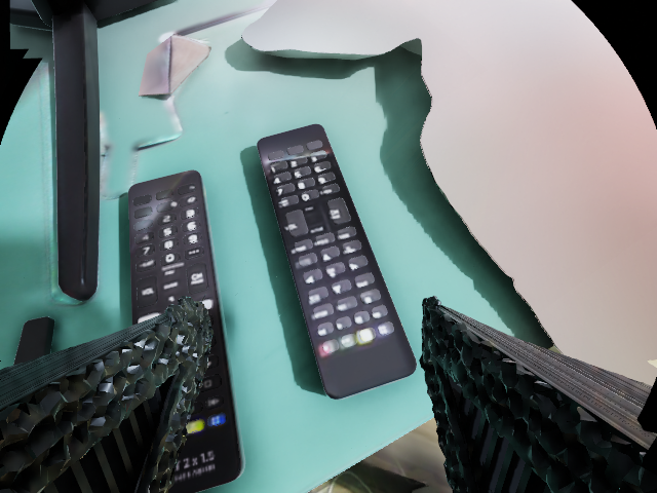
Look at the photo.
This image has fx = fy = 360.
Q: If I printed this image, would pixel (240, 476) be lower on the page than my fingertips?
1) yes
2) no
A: 1
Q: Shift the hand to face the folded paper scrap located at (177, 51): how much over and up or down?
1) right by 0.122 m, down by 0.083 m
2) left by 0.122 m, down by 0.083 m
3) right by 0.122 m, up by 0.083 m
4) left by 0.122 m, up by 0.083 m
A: 4
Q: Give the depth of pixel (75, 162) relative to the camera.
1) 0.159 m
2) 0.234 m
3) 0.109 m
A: 2
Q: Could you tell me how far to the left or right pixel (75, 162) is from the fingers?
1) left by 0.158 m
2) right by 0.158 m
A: 1
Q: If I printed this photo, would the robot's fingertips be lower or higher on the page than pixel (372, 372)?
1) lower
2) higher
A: 2
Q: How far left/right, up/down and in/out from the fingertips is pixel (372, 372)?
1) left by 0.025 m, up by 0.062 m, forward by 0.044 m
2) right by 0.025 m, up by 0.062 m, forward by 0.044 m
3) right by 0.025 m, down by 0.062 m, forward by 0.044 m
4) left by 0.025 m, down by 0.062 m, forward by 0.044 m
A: 3
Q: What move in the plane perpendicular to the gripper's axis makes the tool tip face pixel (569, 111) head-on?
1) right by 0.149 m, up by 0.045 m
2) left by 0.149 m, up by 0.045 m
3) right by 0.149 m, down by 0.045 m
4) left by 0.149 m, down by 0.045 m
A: 1
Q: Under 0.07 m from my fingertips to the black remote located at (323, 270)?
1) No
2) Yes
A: 1
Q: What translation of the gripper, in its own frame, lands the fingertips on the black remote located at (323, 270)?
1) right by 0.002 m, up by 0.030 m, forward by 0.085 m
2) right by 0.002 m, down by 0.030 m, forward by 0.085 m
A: 2
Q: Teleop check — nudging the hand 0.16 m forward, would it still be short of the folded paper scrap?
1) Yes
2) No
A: 1
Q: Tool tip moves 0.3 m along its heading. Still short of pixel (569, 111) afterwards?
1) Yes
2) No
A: 2
